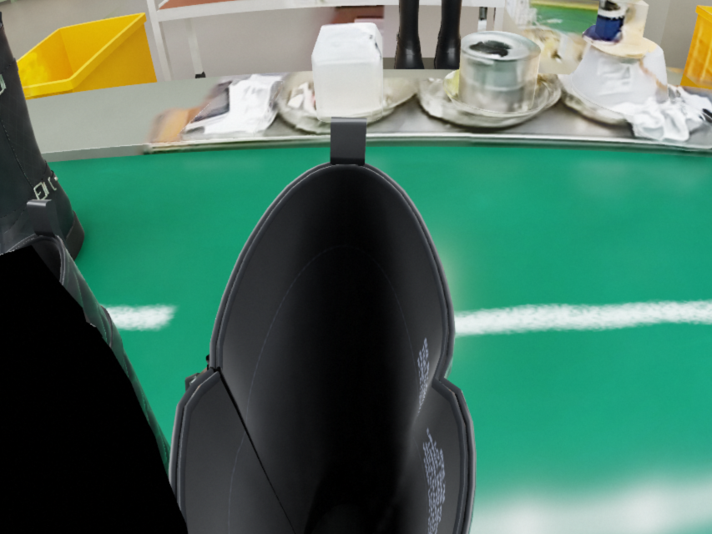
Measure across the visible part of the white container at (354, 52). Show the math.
True span ≈ 10.8 cm
Opposite edges: (313, 73), (382, 71)
Span in the image = √((382 - 313)² + (73 - 71)²) = 69 px
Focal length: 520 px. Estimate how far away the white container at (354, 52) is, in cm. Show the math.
Distance from the camera = focal length · true span / span in the image = 520 · 10.8 / 69 = 81.4 cm
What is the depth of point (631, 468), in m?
0.422
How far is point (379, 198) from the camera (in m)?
0.167
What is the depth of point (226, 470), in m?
0.118
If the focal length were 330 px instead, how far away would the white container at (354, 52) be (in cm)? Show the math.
Distance from the camera = focal length · true span / span in the image = 330 · 10.8 / 69 = 51.7 cm
